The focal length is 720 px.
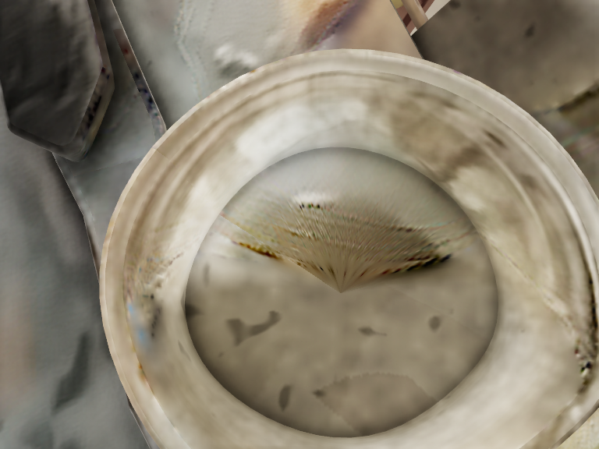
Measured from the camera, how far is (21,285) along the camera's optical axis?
249mm

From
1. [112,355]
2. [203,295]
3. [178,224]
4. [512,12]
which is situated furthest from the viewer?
[512,12]

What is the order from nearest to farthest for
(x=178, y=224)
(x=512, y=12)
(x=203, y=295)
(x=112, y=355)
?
(x=112, y=355) < (x=178, y=224) < (x=203, y=295) < (x=512, y=12)

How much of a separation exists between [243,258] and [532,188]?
3.28 inches

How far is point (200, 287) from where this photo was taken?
20.8 centimetres

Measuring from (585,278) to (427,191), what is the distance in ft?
0.189

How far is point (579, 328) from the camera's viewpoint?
169mm

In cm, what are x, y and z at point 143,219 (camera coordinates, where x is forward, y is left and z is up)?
(16.5, 3.6, 0.1)

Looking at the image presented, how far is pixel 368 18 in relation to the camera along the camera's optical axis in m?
0.269

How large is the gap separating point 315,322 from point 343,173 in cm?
4.5

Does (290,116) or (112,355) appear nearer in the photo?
(112,355)

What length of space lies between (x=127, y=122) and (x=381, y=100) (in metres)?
0.102

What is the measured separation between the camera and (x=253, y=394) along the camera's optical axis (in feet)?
0.676

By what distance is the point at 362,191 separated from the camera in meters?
0.211

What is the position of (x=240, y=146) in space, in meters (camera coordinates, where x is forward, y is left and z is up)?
(0.184, 0.015, 0.020)

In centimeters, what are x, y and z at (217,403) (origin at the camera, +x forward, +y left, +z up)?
(18.6, 2.1, -4.6)

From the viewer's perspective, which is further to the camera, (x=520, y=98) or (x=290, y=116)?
(x=520, y=98)

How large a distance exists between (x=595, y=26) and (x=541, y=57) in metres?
0.020

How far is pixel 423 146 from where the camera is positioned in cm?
19.4

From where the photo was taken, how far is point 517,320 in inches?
7.75

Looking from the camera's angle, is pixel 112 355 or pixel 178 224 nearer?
pixel 112 355

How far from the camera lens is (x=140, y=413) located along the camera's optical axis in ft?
0.515

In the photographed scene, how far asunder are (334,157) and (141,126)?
7.3cm
